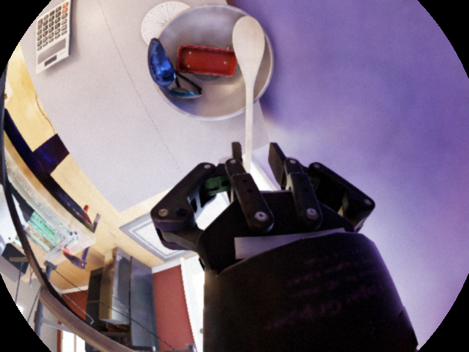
Left or right: where is the red container at (193, 59) relative to the jaws? left
Does the point at (154, 193) lie left or right of the jaws? left
Euclidean distance, fingertips → the wooden spoon at (249, 45)? 182 millimetres
